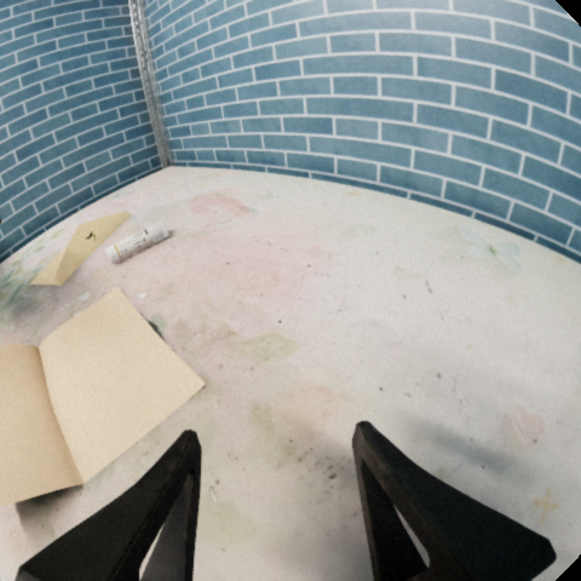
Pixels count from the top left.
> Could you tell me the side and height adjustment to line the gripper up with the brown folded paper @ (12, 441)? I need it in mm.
left by 209, down by 75
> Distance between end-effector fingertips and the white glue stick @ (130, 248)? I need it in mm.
355
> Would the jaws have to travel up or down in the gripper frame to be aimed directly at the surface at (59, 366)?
down
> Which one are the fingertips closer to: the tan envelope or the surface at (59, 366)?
surface at (59, 366)
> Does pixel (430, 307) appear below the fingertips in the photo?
no
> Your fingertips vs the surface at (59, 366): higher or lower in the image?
lower
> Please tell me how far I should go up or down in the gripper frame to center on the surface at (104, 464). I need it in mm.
down by 88
